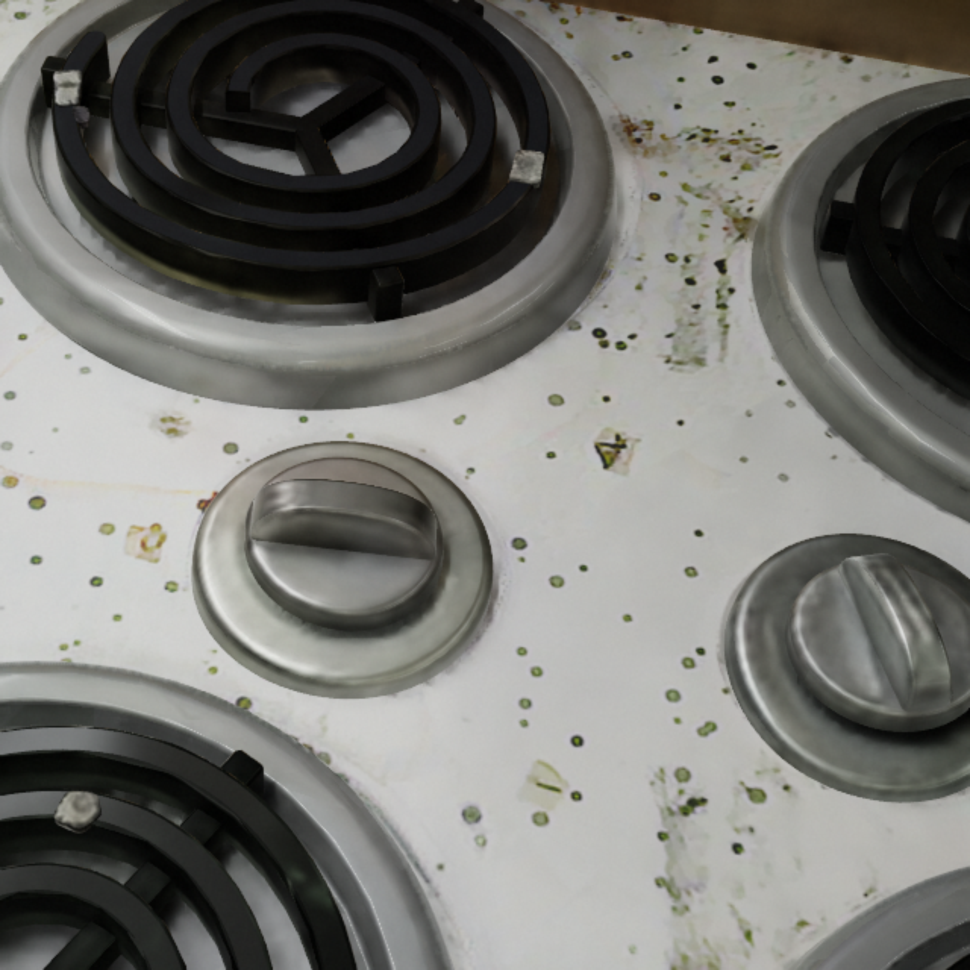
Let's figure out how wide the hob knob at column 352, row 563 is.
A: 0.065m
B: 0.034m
B
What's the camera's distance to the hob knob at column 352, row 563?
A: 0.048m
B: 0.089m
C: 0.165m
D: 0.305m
D
